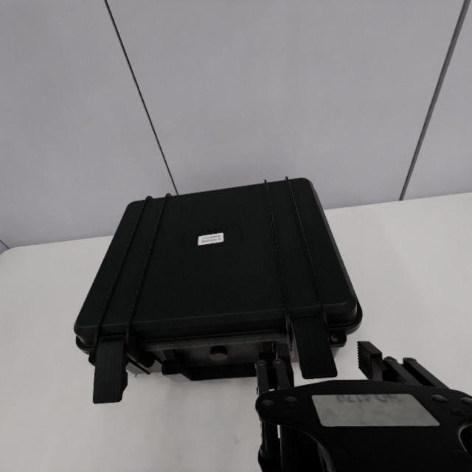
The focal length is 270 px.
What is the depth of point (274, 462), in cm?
11.1
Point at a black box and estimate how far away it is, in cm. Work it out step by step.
Position in the image: (179, 310)
Edge pixels: (83, 303), (347, 272)
Span in the image = √((347 − 83)² + (303 − 272)²) = 266 px
Actual span ≈ 25.7 cm
Depth = focal length × actual span ÷ span in the image = 270 × 25.7 ÷ 266 = 26.1 cm
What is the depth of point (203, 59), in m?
0.34
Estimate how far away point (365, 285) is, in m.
0.38
